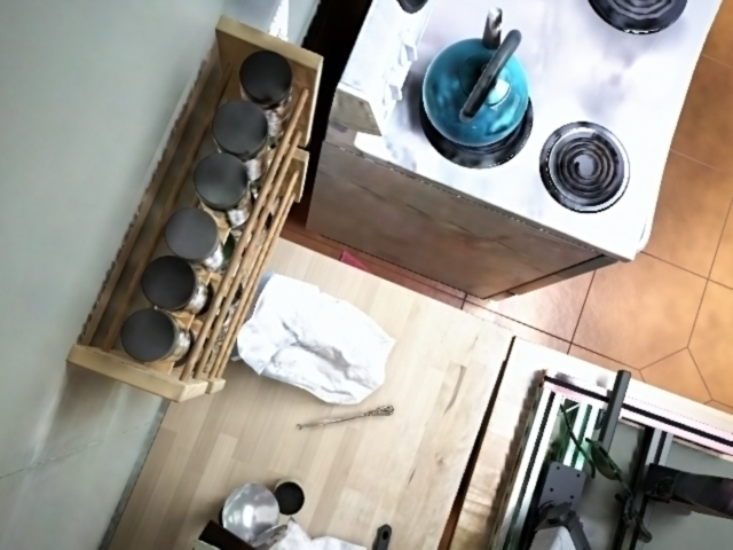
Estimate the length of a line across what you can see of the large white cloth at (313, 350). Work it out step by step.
True size ≈ 16.2 cm
Edge pixels: (299, 387), (335, 298)
Size in pixels = √((335 − 299)² + (387 − 298)²) = 96 px
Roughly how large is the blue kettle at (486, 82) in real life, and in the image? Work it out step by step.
True size ≈ 18.7 cm
Edge pixels: (435, 127), (515, 57)
Size in pixels = √((515 − 435)² + (127 − 57)²) = 106 px
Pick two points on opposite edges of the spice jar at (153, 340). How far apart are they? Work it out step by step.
True size ≈ 4.2 cm
Edge pixels: (143, 362), (167, 314)
Size in pixels = √((167 − 143)² + (362 − 314)²) = 54 px
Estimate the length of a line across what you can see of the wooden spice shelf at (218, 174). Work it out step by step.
True size ≈ 32.4 cm
Edge pixels: (131, 385), (275, 36)
Size in pixels = √((275 − 131)² + (385 − 36)²) = 378 px
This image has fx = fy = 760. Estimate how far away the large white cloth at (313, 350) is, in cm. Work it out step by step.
Distance = focal length × true size ÷ size in pixels = 760 × 16.2 ÷ 96 = 128.2 cm
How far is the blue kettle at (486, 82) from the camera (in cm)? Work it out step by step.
Distance = focal length × true size ÷ size in pixels = 760 × 18.7 ÷ 106 = 134.1 cm
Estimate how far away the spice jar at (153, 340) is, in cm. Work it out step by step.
Distance = focal length × true size ÷ size in pixels = 760 × 4.2 ÷ 54 = 59.1 cm
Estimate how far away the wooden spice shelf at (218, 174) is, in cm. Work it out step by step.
Distance = focal length × true size ÷ size in pixels = 760 × 32.4 ÷ 378 = 65.1 cm
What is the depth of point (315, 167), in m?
2.335
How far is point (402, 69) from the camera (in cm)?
127.3
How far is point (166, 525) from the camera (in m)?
1.274
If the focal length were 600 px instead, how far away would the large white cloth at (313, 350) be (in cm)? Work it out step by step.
Distance = focal length × true size ÷ size in pixels = 600 × 16.2 ÷ 96 = 101.2 cm
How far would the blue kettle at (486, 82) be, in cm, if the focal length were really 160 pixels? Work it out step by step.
Distance = focal length × true size ÷ size in pixels = 160 × 18.7 ÷ 106 = 28.2 cm
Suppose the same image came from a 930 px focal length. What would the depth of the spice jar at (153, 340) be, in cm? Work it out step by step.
Distance = focal length × true size ÷ size in pixels = 930 × 4.2 ÷ 54 = 72.3 cm
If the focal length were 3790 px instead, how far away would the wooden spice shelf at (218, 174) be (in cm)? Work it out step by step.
Distance = focal length × true size ÷ size in pixels = 3790 × 32.4 ÷ 378 = 324.9 cm
